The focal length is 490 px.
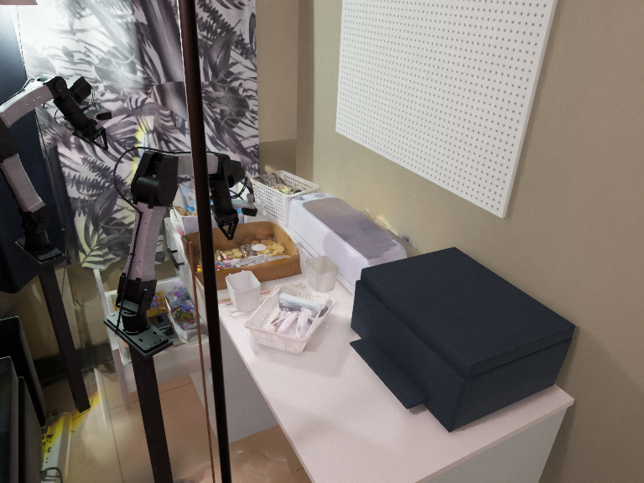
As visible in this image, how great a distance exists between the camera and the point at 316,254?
162.6 centimetres

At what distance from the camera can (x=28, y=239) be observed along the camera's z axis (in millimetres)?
1590

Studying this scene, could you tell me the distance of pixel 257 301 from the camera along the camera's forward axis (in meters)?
1.372

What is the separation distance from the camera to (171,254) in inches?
68.66

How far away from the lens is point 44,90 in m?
1.482

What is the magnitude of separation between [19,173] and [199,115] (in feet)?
3.923

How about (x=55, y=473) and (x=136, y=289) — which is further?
(x=55, y=473)

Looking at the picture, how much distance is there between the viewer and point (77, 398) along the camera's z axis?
1935mm

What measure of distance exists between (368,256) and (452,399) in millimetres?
512

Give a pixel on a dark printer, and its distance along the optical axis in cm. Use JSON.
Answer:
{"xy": [444, 321], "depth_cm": 107.3}

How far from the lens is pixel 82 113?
5.309 ft

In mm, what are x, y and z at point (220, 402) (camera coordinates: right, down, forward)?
(-171, 270, 814)

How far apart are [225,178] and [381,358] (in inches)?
26.50

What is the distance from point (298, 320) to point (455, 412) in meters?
0.480

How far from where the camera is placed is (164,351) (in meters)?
1.591

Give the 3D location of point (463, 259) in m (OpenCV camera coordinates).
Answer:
(0.384, 0.049, 1.321)

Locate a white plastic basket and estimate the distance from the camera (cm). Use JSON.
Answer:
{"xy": [287, 210], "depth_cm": 181.7}

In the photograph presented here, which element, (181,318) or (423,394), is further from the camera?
(181,318)

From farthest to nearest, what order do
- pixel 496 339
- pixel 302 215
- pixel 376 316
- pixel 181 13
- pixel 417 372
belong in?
pixel 302 215 > pixel 376 316 > pixel 417 372 > pixel 496 339 > pixel 181 13

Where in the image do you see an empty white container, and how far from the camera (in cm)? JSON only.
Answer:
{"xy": [249, 295], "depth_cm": 134.6}
